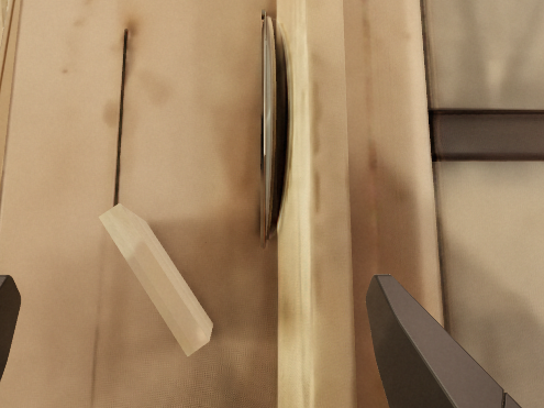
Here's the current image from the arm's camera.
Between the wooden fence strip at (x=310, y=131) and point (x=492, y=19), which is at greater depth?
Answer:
point (x=492, y=19)
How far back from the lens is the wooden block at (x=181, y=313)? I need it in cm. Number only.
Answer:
26.8
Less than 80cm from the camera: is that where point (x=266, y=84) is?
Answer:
Yes.
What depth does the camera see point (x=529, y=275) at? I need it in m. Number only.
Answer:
0.414
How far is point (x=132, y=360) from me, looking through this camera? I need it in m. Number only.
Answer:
0.353
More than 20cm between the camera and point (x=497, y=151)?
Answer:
Yes.
